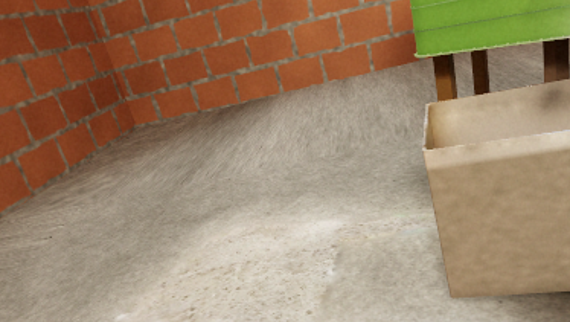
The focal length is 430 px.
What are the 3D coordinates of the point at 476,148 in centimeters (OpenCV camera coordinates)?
(28.0, -1.7, 62.0)

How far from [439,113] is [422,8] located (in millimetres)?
228

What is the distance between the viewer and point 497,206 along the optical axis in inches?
25.38

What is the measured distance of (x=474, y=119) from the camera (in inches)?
32.33

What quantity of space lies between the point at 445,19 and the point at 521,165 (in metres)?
0.390

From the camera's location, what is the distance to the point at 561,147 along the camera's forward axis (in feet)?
1.940

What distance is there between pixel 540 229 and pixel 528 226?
0.018 meters

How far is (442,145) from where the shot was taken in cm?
85.7

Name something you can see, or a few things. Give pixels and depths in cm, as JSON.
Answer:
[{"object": "cardboard box", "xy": [512, 223], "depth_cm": 64.9}]

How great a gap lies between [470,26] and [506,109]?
18.1 centimetres

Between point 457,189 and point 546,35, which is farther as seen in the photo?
point 546,35

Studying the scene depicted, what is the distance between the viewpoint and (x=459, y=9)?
0.851 m

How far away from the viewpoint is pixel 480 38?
849 millimetres

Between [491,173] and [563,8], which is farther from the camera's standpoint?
[563,8]

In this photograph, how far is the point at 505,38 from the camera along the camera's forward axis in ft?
2.705

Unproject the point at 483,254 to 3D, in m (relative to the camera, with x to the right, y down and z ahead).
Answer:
(0.321, 0.148, 0.679)

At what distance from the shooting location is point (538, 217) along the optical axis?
25.03 inches

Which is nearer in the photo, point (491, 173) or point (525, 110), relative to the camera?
point (491, 173)
